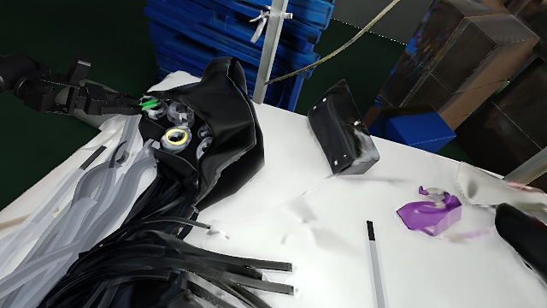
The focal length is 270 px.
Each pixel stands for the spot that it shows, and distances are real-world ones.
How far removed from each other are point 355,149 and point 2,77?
3.014 feet

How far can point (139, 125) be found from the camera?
0.866 metres

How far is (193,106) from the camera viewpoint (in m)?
0.756

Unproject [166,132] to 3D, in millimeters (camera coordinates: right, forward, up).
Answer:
(-330, 829, 67)

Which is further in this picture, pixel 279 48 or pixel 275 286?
pixel 279 48

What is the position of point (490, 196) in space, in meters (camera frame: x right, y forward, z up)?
(0.733, 0.912, -0.143)

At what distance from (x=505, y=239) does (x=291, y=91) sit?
3.345 feet

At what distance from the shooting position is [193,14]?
4.541 ft

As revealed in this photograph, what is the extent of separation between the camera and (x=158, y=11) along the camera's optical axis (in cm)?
144.4

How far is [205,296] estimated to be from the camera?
0.576 metres

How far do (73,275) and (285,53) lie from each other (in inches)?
43.36

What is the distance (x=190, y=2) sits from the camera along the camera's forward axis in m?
1.361

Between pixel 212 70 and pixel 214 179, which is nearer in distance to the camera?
pixel 214 179

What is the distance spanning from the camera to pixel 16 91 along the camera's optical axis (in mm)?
651

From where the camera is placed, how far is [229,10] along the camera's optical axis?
125.7 cm

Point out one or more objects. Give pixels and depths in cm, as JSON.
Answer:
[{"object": "translucent grey strips", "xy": [20, 237], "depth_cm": 59.4}, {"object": "black bag", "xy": [232, 157], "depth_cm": 70.9}, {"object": "black case", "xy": [331, 112], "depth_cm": 90.4}]

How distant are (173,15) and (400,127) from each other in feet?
4.308

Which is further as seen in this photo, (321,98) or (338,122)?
(321,98)
